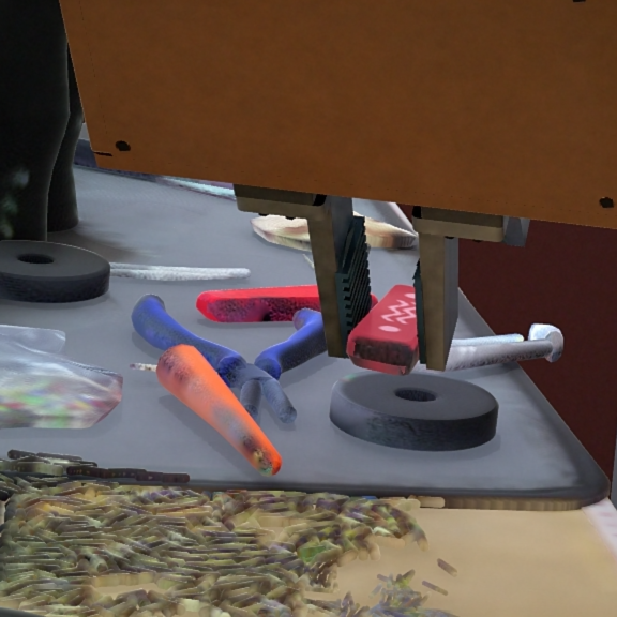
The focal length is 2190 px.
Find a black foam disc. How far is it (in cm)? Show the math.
Location: (439, 403)
Edge pixels: (331, 400), (496, 420)
Span in pixels = sqrt((496 - 331)^2 + (420 - 400)^2) = 166 px
True span: about 6.2 cm
Distance = focal length * true span / span in pixels = 2190 * 6.2 / 166 = 81.8 cm
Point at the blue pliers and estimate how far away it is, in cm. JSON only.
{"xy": [236, 365], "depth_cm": 84.2}
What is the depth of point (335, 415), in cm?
81.3
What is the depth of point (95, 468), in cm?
73.8
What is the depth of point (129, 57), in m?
0.59
